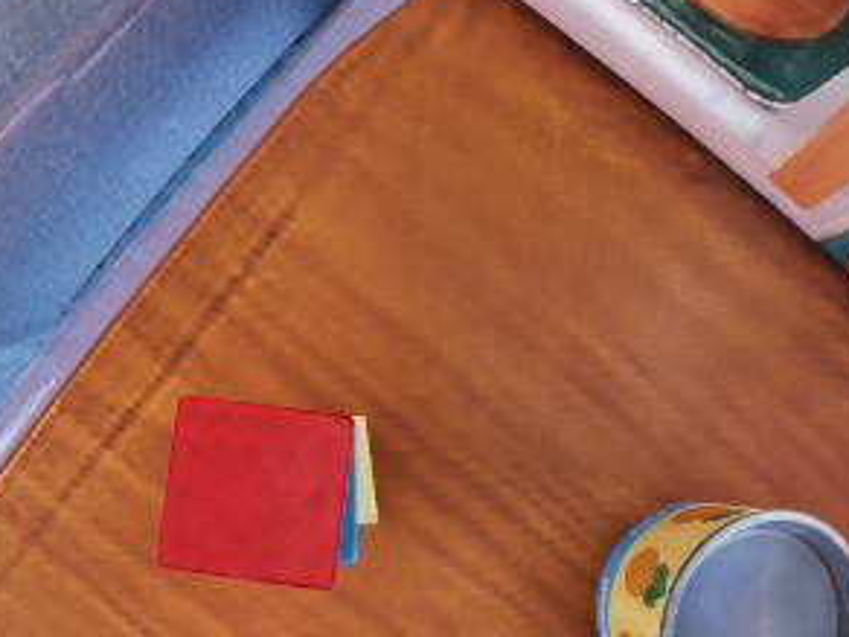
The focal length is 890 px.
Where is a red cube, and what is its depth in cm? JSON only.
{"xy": [283, 510], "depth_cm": 14.4}
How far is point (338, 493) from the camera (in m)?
0.145
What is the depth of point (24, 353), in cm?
51.3
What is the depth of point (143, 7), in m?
0.379
